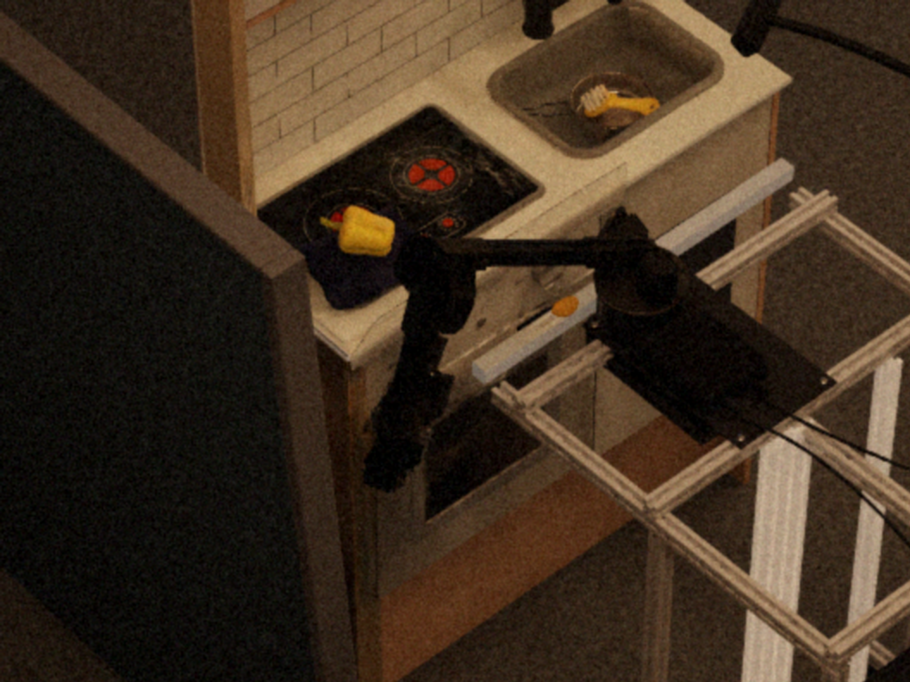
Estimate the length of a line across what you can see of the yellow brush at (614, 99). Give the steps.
Real size ≈ 8.4 cm
Edges: (581, 101), (654, 98)
Size in pixels = √((654 − 581)² + (101 − 98)²) = 73 px
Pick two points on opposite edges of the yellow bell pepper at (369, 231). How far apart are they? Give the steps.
Real size ≈ 7.3 cm
Edges: (327, 227), (394, 234)
Size in pixels = √((394 − 327)² + (234 − 227)²) = 67 px
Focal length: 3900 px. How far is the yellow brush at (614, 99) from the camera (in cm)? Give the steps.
Depth = focal length × real size / size in pixels = 3900 × 8.4 / 73 = 448.8 cm
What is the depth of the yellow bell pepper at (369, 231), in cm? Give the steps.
Depth = focal length × real size / size in pixels = 3900 × 7.3 / 67 = 424.9 cm
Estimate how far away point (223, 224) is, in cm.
371.2
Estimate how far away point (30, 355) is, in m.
4.288
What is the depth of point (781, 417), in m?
4.002
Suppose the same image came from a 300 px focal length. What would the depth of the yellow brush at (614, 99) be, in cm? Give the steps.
Depth = focal length × real size / size in pixels = 300 × 8.4 / 73 = 34.5 cm
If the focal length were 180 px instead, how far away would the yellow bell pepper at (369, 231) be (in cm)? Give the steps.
Depth = focal length × real size / size in pixels = 180 × 7.3 / 67 = 19.6 cm
